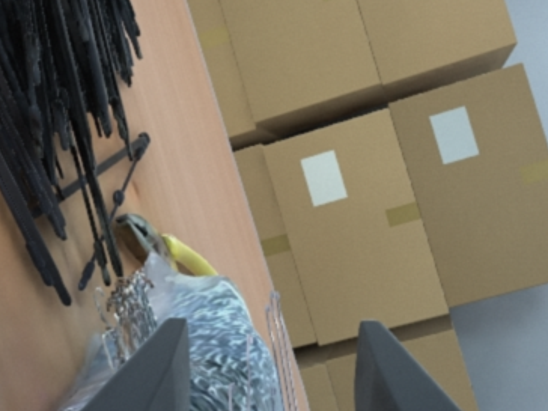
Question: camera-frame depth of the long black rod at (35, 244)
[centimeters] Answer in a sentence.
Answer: Relative to the camera, the long black rod at (35, 244) sits at a depth of 33.1 centimeters.

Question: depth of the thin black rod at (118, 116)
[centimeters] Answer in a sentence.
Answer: Relative to the camera, the thin black rod at (118, 116) sits at a depth of 39.9 centimeters.

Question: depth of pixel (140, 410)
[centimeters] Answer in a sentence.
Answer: Relative to the camera, pixel (140, 410) sits at a depth of 8.3 centimeters.

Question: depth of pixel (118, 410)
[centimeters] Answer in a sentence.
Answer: Relative to the camera, pixel (118, 410) sits at a depth of 8.3 centimeters.

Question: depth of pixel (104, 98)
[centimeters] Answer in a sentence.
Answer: Relative to the camera, pixel (104, 98) sits at a depth of 38.6 centimeters.

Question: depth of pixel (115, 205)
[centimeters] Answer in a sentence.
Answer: Relative to the camera, pixel (115, 205) sits at a depth of 44.3 centimeters.

